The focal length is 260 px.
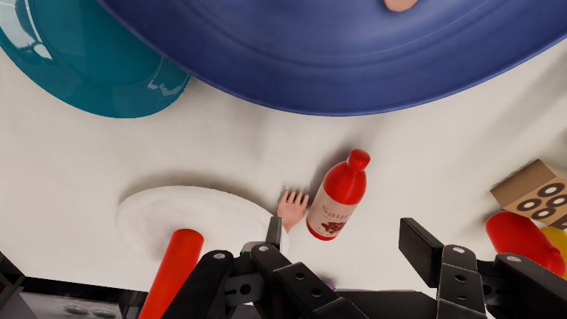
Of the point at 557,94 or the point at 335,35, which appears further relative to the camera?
the point at 557,94

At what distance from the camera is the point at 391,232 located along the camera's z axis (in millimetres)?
280

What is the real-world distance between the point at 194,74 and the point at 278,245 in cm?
9.1

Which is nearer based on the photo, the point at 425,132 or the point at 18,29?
the point at 18,29

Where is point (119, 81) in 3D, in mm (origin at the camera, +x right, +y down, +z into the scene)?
(-99, -47, 156)

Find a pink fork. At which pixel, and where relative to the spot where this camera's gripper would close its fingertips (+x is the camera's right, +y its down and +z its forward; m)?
(291, 207), offset (-0.029, 0.005, 0.081)

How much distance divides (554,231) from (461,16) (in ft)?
0.88

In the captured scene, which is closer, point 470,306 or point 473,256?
point 470,306

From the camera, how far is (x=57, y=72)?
147 millimetres

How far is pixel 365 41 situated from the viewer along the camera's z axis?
140mm

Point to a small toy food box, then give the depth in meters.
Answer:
[536,193], 0.200 meters

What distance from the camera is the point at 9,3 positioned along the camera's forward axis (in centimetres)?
12.6

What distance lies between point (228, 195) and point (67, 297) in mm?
1462

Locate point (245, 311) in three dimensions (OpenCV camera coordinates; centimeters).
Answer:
(-20.8, 83.0, 140.7)

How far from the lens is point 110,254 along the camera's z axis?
0.34m

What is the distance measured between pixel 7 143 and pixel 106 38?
0.15m

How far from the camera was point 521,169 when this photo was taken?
211mm

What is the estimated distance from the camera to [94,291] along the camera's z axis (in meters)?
1.23

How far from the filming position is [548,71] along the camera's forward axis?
0.511 ft
